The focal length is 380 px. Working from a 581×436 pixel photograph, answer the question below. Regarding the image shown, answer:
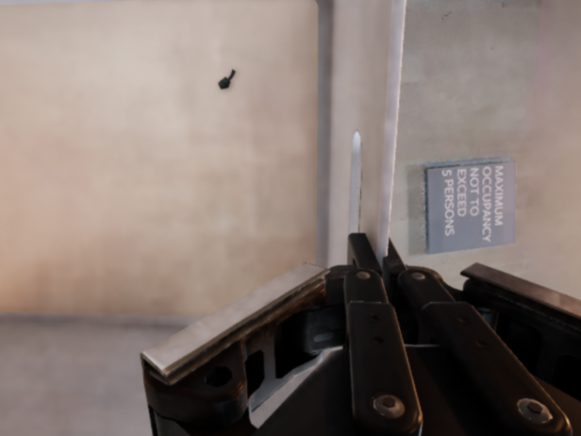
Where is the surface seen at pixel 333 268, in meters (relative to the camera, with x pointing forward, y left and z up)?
(0.138, -0.016, -0.018)

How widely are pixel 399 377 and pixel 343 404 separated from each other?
0.012m

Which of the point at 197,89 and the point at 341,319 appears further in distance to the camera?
the point at 197,89

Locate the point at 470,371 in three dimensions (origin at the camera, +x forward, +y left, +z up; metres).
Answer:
(0.078, -0.037, -0.031)

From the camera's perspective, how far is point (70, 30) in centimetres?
26.6

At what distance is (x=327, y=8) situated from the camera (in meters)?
0.249

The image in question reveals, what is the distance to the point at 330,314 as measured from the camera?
116mm

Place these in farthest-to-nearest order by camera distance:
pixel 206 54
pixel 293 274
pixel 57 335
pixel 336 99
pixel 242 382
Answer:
1. pixel 57 335
2. pixel 206 54
3. pixel 336 99
4. pixel 293 274
5. pixel 242 382

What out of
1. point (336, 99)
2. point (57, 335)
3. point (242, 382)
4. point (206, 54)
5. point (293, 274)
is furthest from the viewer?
point (57, 335)

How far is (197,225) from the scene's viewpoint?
12.16 inches

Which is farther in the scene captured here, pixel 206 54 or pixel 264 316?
pixel 206 54

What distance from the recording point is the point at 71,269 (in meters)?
0.330

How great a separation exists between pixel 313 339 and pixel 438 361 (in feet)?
0.132

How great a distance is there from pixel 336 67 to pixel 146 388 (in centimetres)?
21.1

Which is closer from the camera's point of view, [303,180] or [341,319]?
[341,319]

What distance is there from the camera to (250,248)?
0.313 meters

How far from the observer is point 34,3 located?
0.261 metres

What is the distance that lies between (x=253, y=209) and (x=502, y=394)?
244mm

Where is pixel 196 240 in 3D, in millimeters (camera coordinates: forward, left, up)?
(313, 78, -18)

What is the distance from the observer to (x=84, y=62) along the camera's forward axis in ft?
0.893

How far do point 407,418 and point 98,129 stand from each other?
0.968 feet

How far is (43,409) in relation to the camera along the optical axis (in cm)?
26.1
